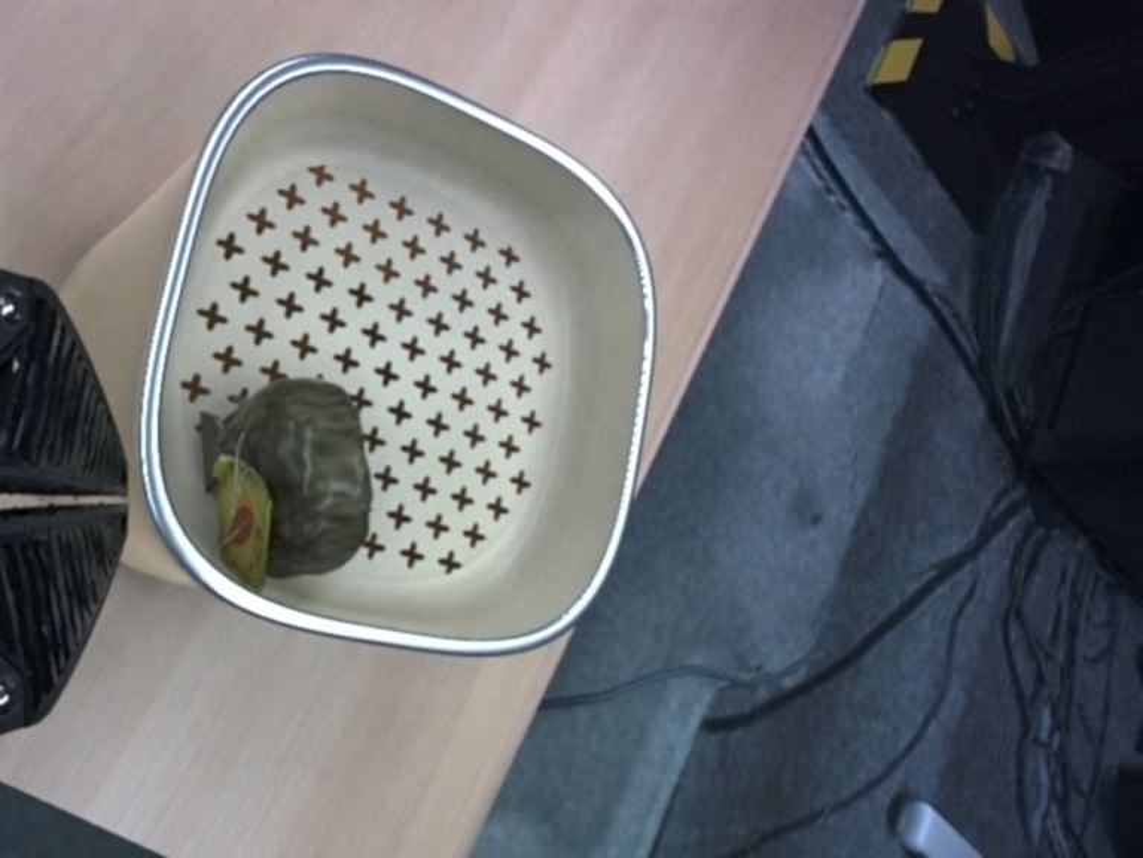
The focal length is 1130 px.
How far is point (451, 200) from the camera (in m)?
0.329
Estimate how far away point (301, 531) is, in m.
0.251
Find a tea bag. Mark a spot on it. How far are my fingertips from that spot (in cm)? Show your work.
Where the fingertips would meet: pixel (103, 500), depth ~ 19.6 cm
Tea bag: pixel (311, 507), depth ~ 25.1 cm
Forward = object depth - fingertip depth = 25.1 - 19.6 = 5.5 cm
Right of the fingertips ~ 2.3 cm
Down from the fingertips ~ 0.5 cm
Distance = sqrt(forward**2 + right**2 + down**2) = sqrt(5.5**2 + 2.3**2 + 0.5**2) = 6.0 cm
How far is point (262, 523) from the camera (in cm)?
25.3
